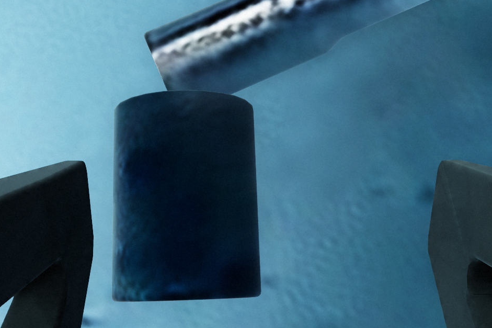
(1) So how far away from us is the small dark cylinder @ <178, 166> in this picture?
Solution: 10.0 centimetres.
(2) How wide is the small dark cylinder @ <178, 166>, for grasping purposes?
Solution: 2.3 centimetres.
